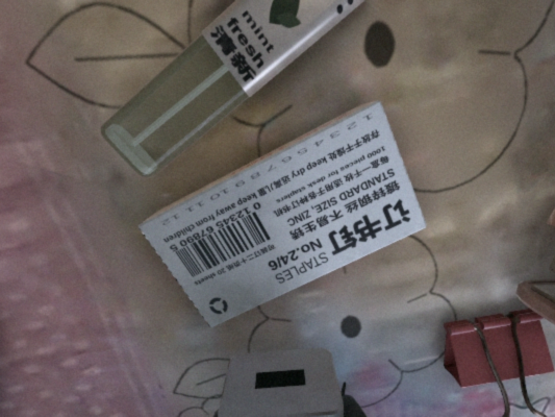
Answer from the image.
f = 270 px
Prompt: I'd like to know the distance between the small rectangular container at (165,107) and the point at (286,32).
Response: around 3.5 cm

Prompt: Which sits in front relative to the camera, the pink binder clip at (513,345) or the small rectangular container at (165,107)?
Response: the small rectangular container

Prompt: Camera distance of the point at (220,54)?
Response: around 6.5 cm

